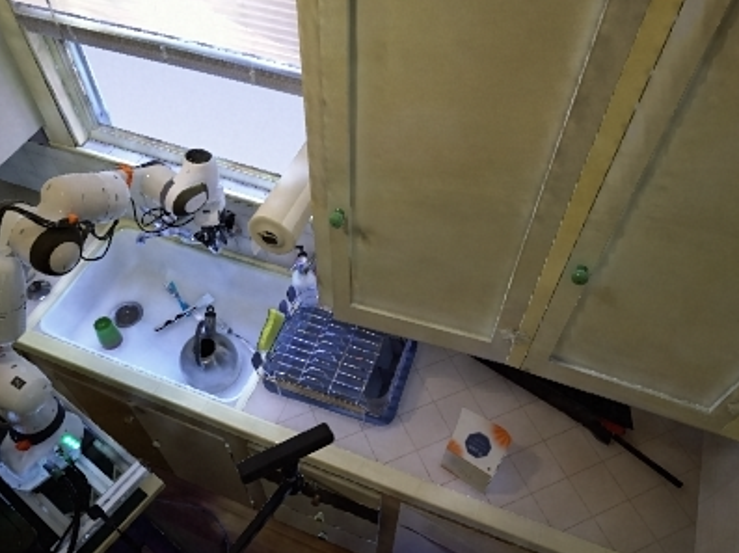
[request] From this vantage point, how far off is the spot at (306,252)?
a) 1.91 m
b) 3.40 m
[reply] a
[request] How much farther away does the dish rack at (334,356) sit than the white box at (477,455)?
a) 0.34 m
b) 0.24 m
c) 0.16 m
d) 0.49 m
[reply] b
[request] What is the depth separation between the spot at (8,412) and the spot at (626,453), the farther of the two?
a) 0.58 m
b) 0.36 m
[reply] b
[request] What depth does the camera see the spot at (514,51) at?
a) 1.50 m
b) 0.85 m
[reply] b
[request] ok so the spot at (510,272) and the spot at (438,162), which one is further away from the camera in this shot
a) the spot at (438,162)
b) the spot at (510,272)
[reply] b
